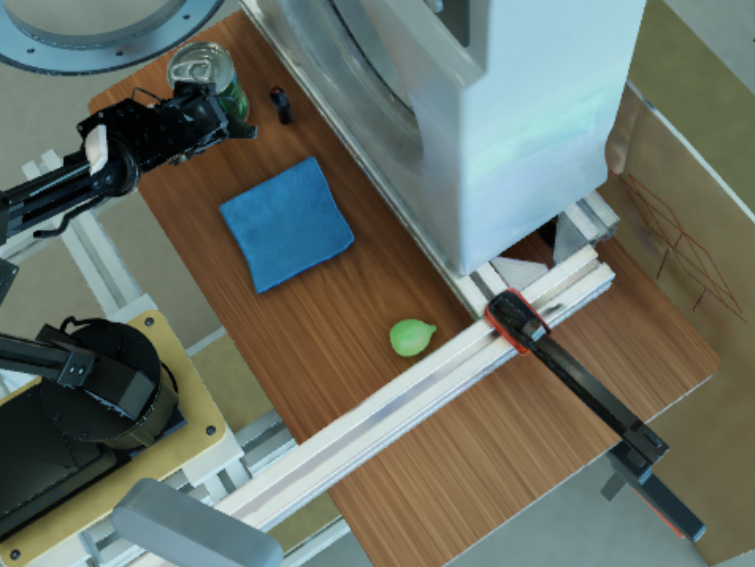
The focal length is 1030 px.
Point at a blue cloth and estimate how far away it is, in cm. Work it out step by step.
Position in the image: (262, 219)
Endpoints: (239, 248), (334, 200)
Apparent size = √((334 - 239)² + (248 - 200)²) = 106 px
True size ≈ 10.6 cm
Depth = focal length × true size / apparent size = 1030 × 10.6 / 106 = 103.0 cm
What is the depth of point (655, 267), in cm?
106.9
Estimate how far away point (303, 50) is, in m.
1.003
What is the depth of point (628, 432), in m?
0.865
